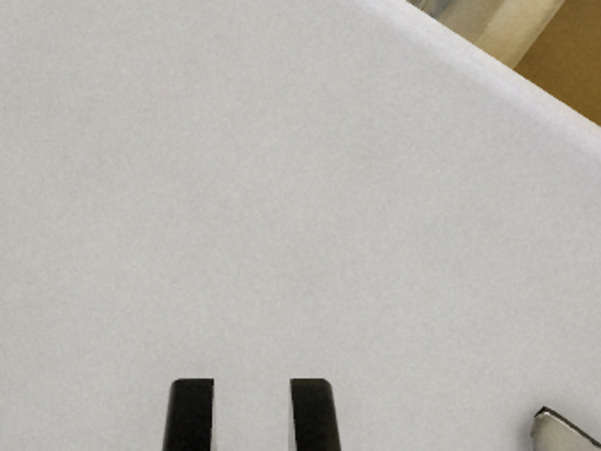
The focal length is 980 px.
How far back from the lens is the point at (68, 114)?
1: 183 millimetres
2: 84 millimetres
3: 39 millimetres
-> 1
Range to the point at (269, 15)?
1: 699 millimetres
2: 280 millimetres
3: 442 millimetres
4: 177 millimetres
-> 4
What is the direct line distance between the point at (278, 363) and the point at (68, 114)?
1: 66 millimetres
2: 130 millimetres
3: 258 millimetres
-> 1
Estimate how far from the lens the point at (278, 363) is.
1: 63 millimetres
2: 203 millimetres
3: 363 millimetres
4: 113 millimetres
-> 2
Where along the depth axis is the point at (585, 107), counting from the camera?
1: 121 millimetres
2: 357 millimetres
3: 208 millimetres
-> 2
